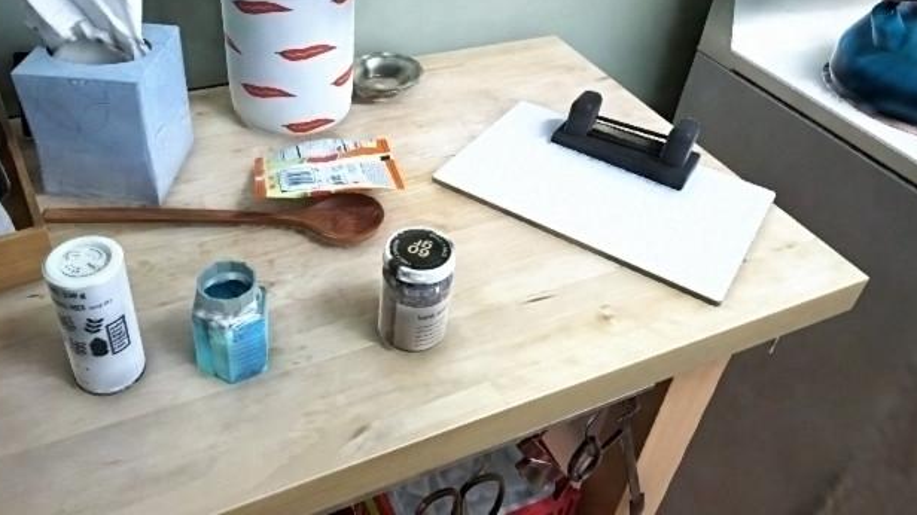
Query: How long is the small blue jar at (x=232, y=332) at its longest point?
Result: 9.1 centimetres.
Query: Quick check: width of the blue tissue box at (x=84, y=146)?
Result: 14.9 centimetres.
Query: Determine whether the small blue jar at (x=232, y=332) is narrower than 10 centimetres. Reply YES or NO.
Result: YES.
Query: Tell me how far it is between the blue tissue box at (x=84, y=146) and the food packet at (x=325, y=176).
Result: 21.6 centimetres.
